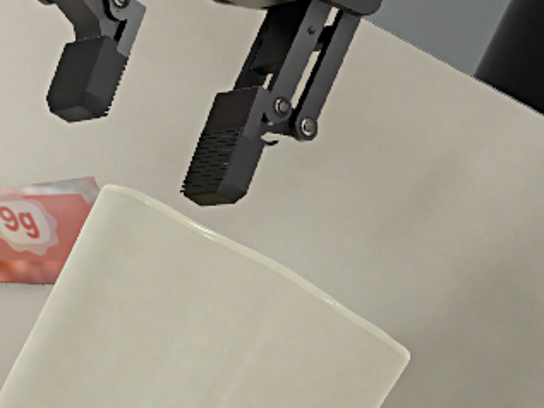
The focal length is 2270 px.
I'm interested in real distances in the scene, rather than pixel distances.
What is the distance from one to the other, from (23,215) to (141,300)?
0.623 feet

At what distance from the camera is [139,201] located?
555 millimetres

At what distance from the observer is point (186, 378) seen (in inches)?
21.23

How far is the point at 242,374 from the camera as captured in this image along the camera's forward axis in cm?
54.0

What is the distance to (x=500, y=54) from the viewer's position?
101.1 centimetres

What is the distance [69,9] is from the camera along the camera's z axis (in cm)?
55.8

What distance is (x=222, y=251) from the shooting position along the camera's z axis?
542 millimetres

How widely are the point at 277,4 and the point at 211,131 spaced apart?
3.9 cm

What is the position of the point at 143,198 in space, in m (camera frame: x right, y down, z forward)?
(-0.031, -0.001, 0.555)

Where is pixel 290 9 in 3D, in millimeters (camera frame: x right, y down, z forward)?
(5, -51, 601)

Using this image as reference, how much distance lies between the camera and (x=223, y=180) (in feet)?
1.882

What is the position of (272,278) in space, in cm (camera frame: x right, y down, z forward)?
(0.0, 1.8, 54.0)

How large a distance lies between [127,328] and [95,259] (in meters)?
0.023

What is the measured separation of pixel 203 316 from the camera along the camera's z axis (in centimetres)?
54.0

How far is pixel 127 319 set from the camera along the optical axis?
54.6 centimetres
